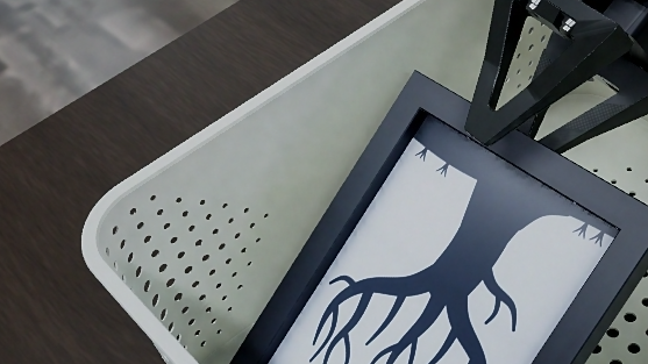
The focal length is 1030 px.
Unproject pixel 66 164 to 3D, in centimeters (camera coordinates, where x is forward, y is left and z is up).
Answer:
(71.5, 17.7, 1.2)

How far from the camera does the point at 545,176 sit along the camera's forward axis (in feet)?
1.563

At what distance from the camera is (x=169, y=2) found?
2.146 m

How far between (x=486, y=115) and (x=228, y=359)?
0.212 meters

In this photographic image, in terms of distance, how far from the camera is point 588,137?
0.494m

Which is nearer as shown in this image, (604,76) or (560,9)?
(560,9)

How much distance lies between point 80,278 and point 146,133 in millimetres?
129

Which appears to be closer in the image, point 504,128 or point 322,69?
point 504,128

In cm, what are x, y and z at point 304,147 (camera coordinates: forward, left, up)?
(54.3, 1.0, 1.8)

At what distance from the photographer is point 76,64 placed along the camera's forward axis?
2048mm

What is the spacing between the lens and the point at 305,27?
78.3 centimetres

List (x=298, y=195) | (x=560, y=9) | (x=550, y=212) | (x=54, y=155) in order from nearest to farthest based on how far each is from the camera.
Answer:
(x=560, y=9), (x=550, y=212), (x=298, y=195), (x=54, y=155)

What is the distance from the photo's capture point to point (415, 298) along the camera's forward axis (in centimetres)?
50.6

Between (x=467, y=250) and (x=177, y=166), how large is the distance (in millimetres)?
145

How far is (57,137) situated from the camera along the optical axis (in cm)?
73.5

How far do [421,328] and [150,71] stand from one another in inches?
14.10

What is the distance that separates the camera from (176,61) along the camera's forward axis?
30.56 inches

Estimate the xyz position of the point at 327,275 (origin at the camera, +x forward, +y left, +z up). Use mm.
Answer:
(537, -2, -48)

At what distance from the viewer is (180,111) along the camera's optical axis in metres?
0.737

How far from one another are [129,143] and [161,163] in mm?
240

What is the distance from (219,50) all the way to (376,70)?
0.254 meters

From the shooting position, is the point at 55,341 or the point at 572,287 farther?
the point at 55,341

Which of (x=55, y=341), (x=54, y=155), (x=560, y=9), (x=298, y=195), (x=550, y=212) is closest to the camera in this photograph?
(x=560, y=9)
